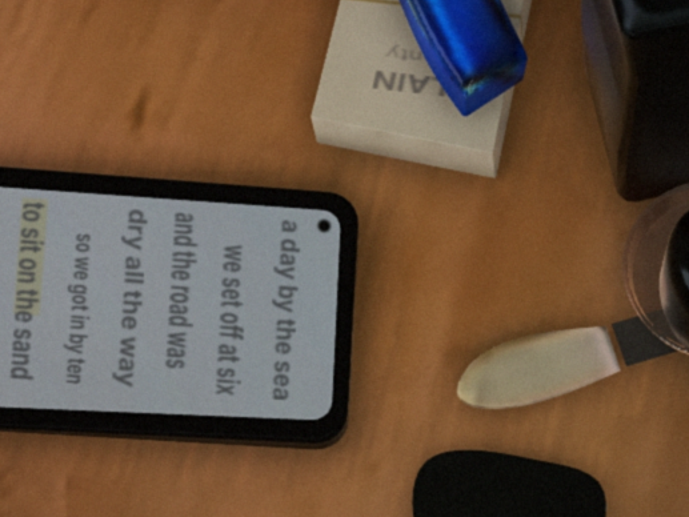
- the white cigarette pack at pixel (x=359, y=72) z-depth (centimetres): 109.8
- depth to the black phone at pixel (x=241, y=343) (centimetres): 108.1
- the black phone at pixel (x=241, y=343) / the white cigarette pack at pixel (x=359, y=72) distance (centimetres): 9.1
